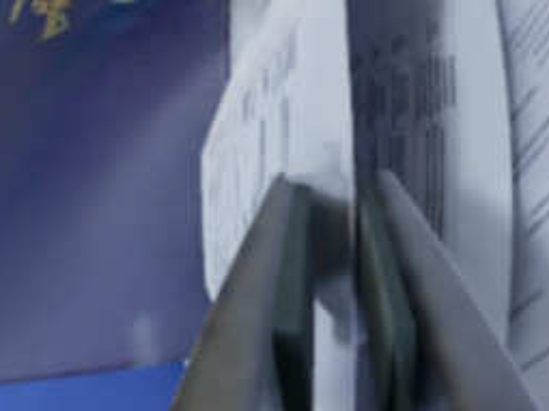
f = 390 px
Input: How far is the spot at (207,115) from the spot at (100,82) in mm?
Output: 99 millimeters
Input: What's the depth to the spot at (100,82) in mm?
Output: 299 millimeters
Input: How far is the spot at (246,164) from me, looking through this camera in mm?
Output: 143 millimeters
Input: Estimate how far from the lens the spot at (207,115) is. Measure in mm.
Output: 332 millimeters
Input: how far between the spot at (22,57) and the spot at (367,388)
Measure in mm.
Output: 354 millimeters
Input: I want to know how far the spot at (367,388) is from the camera. Measure in mm.
Output: 144 millimeters
